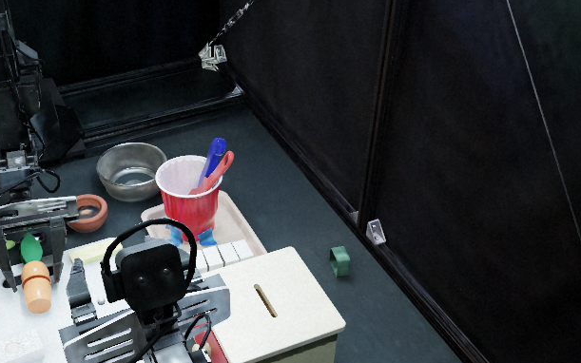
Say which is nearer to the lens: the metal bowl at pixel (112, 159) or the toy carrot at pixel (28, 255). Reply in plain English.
The toy carrot sits closer.
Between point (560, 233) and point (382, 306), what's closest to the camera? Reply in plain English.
Should be point (560, 233).
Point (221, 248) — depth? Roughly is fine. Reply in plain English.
I'd say 110 centimetres.
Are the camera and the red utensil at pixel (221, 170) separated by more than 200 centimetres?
no
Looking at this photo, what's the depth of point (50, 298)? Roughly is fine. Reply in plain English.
I'd estimate 102 centimetres.
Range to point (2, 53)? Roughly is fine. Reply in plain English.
Roughly 105 centimetres.
